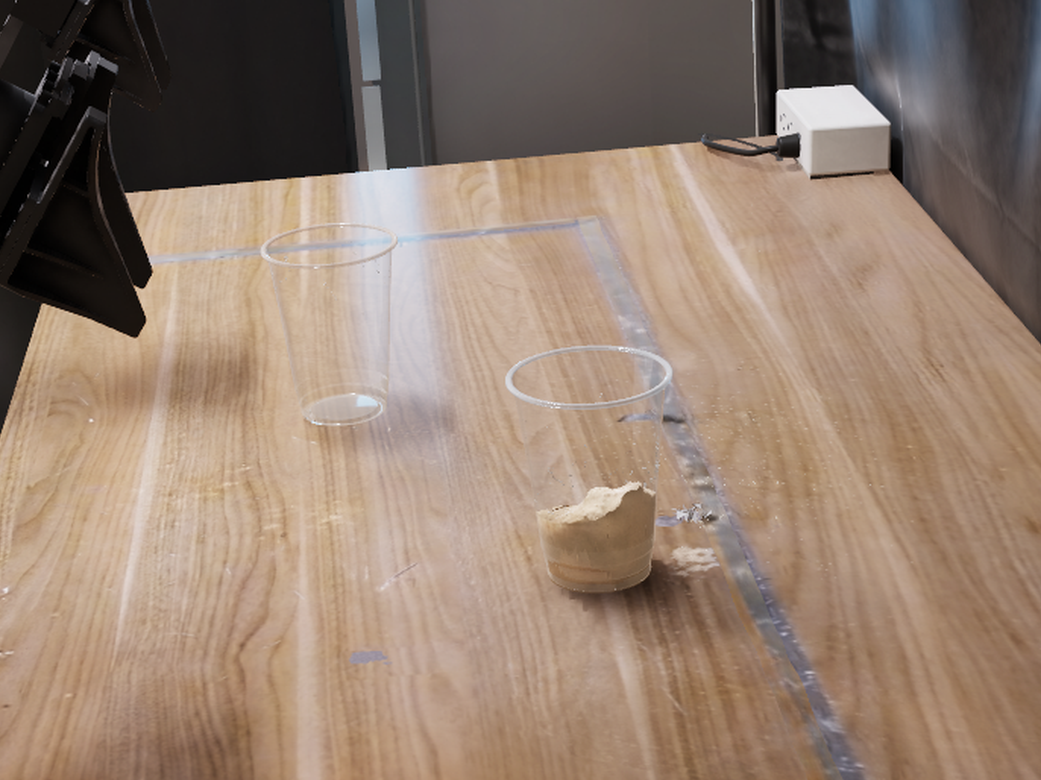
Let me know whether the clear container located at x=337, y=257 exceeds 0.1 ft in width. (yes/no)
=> yes
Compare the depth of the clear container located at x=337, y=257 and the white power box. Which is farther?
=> I think the white power box.
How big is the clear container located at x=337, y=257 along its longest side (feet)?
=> around 0.5 ft
